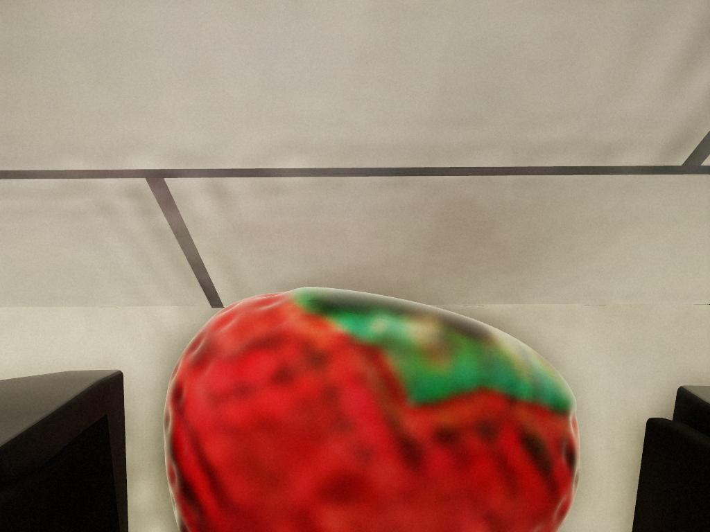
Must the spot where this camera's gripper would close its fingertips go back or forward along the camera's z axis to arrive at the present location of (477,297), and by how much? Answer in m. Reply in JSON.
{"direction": "forward", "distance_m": 0.024}

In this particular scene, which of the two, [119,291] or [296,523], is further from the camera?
[119,291]

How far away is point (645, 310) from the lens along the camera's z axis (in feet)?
0.325

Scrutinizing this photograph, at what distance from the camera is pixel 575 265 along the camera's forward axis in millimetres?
87

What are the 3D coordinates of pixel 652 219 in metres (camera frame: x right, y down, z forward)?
(0.032, -0.005, 0.076)

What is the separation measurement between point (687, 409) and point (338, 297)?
0.036 meters

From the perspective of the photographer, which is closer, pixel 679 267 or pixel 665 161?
pixel 665 161

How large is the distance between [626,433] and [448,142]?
5.2 cm

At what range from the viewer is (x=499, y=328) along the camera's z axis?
0.098 meters

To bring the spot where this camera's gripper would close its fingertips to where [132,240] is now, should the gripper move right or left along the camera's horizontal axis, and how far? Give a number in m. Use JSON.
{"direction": "left", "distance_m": 0.028}

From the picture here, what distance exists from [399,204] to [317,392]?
2.5 centimetres

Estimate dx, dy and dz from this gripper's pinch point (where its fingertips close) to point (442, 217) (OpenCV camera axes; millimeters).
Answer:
(6, -27, 2)

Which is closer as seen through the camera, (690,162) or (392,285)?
(690,162)

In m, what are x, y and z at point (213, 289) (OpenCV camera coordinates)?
(-0.018, 0.003, 0.092)

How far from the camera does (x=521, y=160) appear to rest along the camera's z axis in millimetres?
65

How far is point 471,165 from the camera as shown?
0.215 feet

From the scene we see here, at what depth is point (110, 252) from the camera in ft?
0.270

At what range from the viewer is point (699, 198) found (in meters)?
0.071

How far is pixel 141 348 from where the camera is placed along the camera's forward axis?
9.7cm

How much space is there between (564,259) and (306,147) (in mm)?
39

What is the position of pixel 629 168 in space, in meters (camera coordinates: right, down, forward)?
(0.025, -0.009, 0.065)

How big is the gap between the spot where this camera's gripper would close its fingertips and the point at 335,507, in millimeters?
20

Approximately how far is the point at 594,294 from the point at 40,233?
2.75 inches

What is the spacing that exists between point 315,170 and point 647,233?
0.039m

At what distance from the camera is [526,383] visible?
0.057 meters
